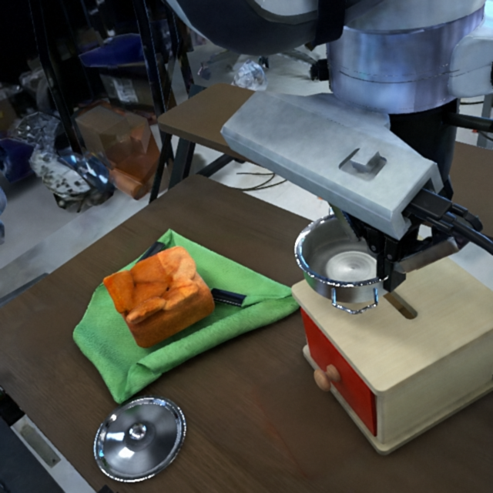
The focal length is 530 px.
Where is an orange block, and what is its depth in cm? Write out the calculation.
Location: (176, 297)
Edges: (121, 315), (198, 274)
Size in the image = sqrt((198 - 121)**2 + (315 - 274)**2) = 87 px
Real size ~ 10.5 cm
Distance from the camera = focal length * real size / size in the image = 530 * 10.5 / 87 = 64.0 cm
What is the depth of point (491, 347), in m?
0.495
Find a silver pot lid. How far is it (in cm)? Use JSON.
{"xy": [148, 441], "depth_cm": 55.4}
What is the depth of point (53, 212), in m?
2.193
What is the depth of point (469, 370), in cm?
50.1
